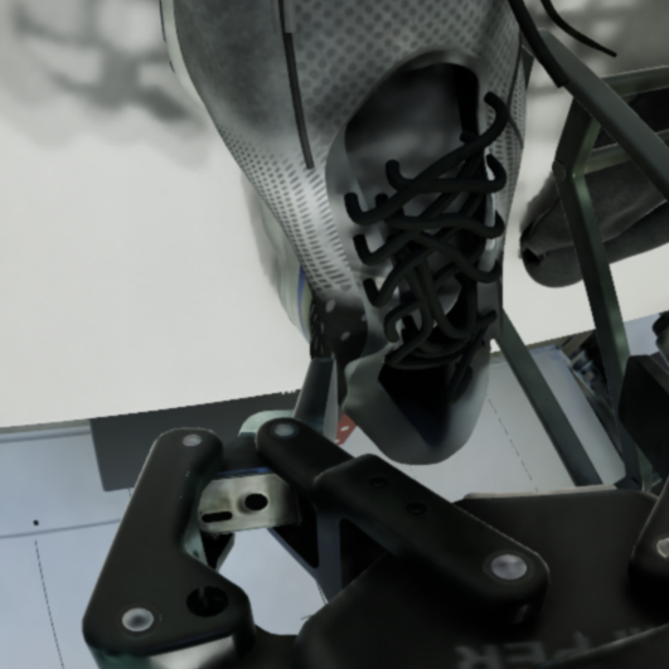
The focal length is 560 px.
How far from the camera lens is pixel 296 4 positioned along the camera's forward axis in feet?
0.344

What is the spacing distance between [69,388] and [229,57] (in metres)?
0.249

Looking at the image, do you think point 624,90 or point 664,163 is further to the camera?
point 624,90

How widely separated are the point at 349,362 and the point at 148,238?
0.108m

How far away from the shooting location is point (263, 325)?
31.9 centimetres

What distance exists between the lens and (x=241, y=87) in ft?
0.403

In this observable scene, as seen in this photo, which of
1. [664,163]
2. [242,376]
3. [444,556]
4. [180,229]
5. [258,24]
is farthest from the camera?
[242,376]

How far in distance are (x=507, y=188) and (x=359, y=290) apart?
0.059 metres

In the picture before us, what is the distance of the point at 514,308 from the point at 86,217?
1.077ft

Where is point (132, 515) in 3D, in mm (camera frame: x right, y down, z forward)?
(-34, 31, 88)

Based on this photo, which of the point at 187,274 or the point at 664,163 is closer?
the point at 664,163

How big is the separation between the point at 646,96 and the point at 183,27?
9.20 inches

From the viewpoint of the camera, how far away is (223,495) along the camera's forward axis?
0.362ft

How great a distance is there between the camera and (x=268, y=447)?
110 mm

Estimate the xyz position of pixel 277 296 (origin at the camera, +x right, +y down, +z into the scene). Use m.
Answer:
(-0.030, -0.020, 0.299)

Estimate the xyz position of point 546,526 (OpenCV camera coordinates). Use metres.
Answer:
(0.035, 0.033, 0.086)

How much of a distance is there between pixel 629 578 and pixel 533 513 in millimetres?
22

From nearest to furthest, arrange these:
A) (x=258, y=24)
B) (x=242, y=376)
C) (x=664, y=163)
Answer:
(x=258, y=24) < (x=664, y=163) < (x=242, y=376)

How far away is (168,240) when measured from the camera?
0.233m

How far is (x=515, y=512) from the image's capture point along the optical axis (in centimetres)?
9.1

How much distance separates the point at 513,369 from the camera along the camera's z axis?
308mm

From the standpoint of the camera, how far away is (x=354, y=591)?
0.253 ft
